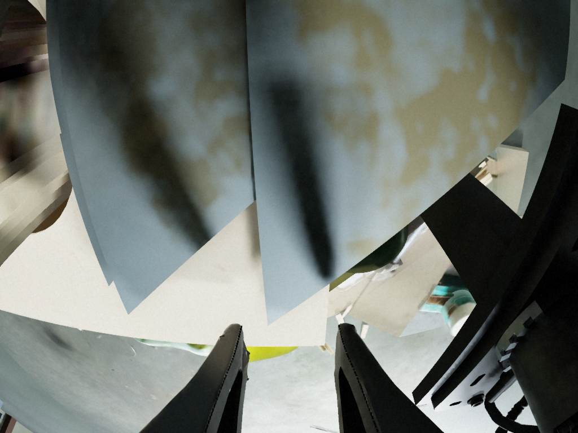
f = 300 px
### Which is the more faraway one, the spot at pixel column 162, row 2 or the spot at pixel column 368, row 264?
The spot at pixel column 368, row 264

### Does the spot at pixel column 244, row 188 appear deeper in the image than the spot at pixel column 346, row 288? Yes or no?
No

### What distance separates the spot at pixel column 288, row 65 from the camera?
63 millimeters

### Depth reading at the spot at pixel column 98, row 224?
88 millimeters

